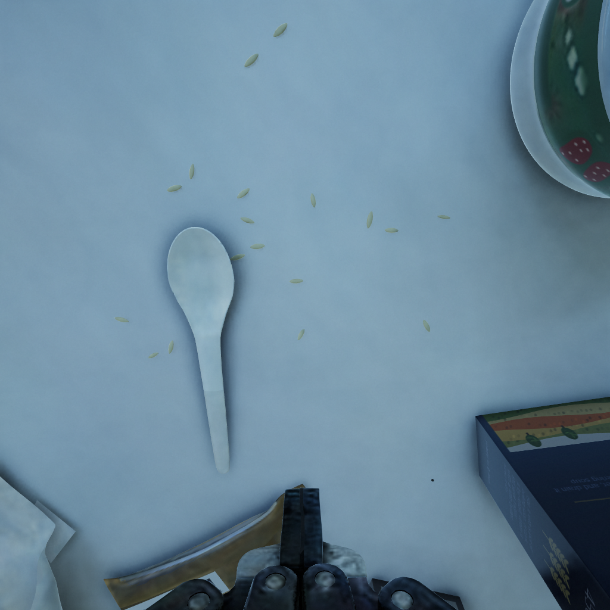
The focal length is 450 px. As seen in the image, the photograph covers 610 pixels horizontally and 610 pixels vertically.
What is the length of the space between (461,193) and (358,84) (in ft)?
0.248

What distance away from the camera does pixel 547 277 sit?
249 millimetres

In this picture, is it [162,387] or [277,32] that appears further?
[162,387]

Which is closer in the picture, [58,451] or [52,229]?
[52,229]

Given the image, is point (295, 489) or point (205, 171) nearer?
point (295, 489)

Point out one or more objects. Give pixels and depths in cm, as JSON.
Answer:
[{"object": "white spoon", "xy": [192, 273], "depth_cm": 24.0}]

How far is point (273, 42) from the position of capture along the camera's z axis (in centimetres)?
21.6

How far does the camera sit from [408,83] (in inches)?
8.73

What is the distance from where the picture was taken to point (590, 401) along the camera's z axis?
26.7cm

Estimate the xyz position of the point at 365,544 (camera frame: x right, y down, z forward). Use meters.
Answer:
(0.039, 0.155, 0.294)

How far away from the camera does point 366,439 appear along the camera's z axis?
27.3 centimetres

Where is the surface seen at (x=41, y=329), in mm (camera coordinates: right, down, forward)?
(-146, 13, 251)

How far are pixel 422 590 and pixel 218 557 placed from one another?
0.648 ft

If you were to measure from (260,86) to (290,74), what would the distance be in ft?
0.050

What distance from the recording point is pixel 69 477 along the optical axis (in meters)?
0.277

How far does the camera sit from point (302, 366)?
260 millimetres

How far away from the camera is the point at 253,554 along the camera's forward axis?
0.429ft

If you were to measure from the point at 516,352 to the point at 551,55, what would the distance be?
15.5cm
